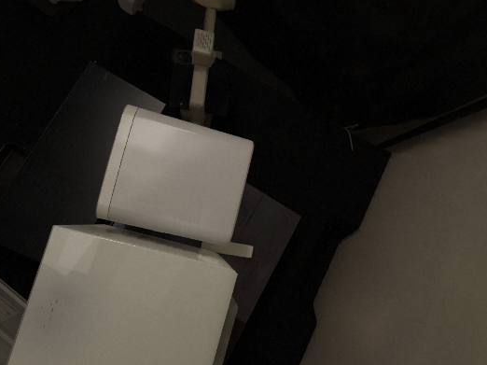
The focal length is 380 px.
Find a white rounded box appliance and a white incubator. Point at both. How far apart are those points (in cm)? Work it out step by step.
White rounded box appliance: pixel (188, 164), depth ≈ 83.3 cm
White incubator: pixel (126, 322), depth ≈ 69.5 cm
Gap across the image ≈ 31.8 cm
Depth gap = 83.3 - 69.5 = 13.8 cm
Total distance = √(gap across the image² + depth gap²) = √(31.8² + 13.8²) = 34.7 cm
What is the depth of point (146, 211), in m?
0.81
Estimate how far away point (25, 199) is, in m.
1.08
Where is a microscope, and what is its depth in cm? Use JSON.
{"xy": [201, 97], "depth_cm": 99.3}
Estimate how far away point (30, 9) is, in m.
1.27
